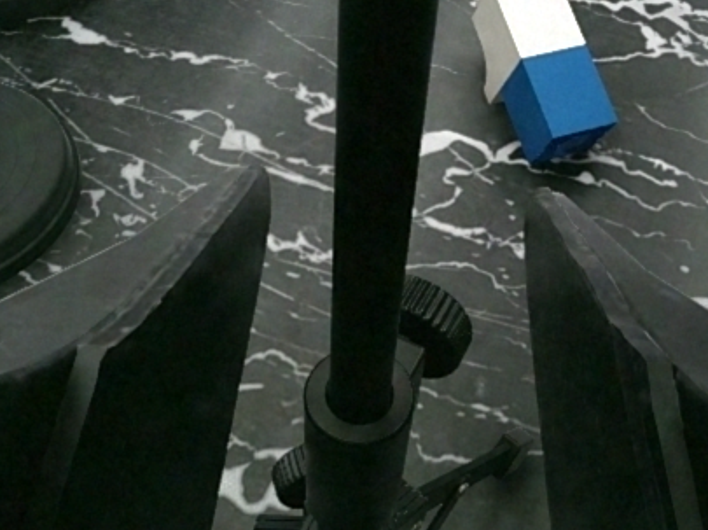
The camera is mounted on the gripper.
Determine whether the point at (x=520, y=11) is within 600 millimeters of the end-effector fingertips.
yep
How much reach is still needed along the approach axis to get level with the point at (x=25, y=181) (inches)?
Approximately 4.6 inches.
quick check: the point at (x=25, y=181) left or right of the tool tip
From what I can see, left.
